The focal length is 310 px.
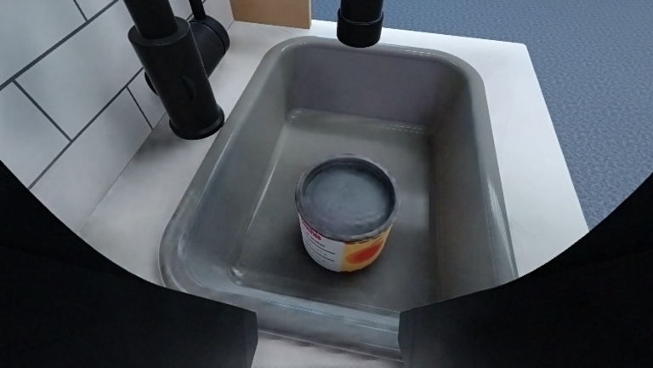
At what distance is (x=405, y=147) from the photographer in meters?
0.287

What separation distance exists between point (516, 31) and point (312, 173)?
1773 millimetres

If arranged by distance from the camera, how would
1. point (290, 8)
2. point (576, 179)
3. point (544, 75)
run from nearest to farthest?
point (290, 8), point (576, 179), point (544, 75)

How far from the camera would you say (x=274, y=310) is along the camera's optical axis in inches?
5.37

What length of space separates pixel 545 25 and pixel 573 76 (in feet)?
1.374

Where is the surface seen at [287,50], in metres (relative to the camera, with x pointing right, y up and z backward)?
(-0.033, 0.113, -0.262)

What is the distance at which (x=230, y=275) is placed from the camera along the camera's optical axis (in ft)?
0.694

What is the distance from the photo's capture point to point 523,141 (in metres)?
0.207

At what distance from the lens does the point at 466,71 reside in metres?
0.244

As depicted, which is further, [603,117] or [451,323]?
[603,117]

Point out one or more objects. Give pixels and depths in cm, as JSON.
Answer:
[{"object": "tin can", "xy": [366, 253], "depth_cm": 19.4}, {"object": "tap lever", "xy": [206, 21], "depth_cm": 19.4}]

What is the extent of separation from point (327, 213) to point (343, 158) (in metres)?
0.041

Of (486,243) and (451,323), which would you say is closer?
(451,323)

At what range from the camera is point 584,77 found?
1.300 metres

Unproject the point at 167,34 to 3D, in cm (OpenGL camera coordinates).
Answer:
(-8.1, 7.6, -15.7)

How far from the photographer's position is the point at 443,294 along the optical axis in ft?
0.658

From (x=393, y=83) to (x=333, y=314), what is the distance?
0.695 feet

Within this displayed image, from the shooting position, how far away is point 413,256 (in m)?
0.224
